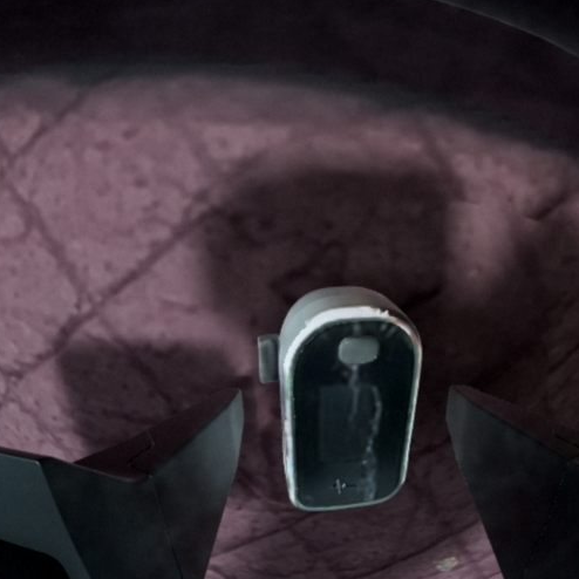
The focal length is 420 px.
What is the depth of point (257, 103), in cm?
9.5
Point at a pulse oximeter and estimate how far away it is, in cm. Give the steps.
Position in the image: (348, 426)
Opposite edges: (281, 405), (418, 387)
Span in pixels = sqrt((418 - 281)^2 + (405 - 387)^2) = 138 px
Actual span ≈ 3.2 cm
Distance = focal length * actual span / span in pixels = 420 * 3.2 / 138 = 9.7 cm
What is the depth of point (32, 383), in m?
0.118
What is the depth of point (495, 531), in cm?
7.6
